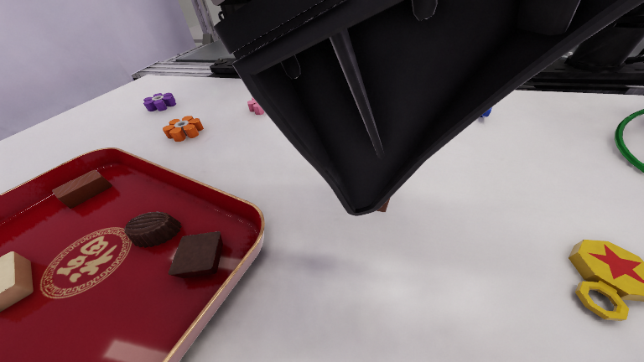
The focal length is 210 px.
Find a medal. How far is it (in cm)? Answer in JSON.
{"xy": [599, 266], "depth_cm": 13.7}
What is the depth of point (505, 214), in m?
0.18
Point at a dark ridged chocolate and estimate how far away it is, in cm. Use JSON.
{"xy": [144, 236], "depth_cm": 16.0}
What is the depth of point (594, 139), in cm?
24.5
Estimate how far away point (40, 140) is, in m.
0.30
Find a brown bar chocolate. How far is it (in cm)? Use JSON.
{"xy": [64, 194], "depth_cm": 19.3}
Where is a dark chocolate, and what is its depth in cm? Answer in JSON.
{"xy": [186, 261], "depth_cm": 14.4}
